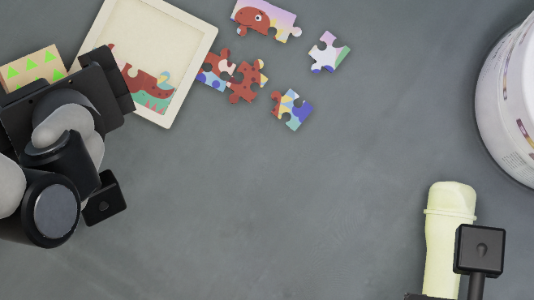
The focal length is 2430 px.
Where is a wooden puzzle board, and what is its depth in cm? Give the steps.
Pixel: (150, 44)
Edges: (91, 27), (193, 79)
Apparent size = √((193 - 91)² + (79 - 27)²) = 114 px
Physical size ≈ 11.0 cm
Distance = focal length × physical size / apparent size = 2430 × 11.0 / 114 = 234.5 cm
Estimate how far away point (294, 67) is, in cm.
233.6
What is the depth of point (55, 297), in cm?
229.1
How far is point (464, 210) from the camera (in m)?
2.289
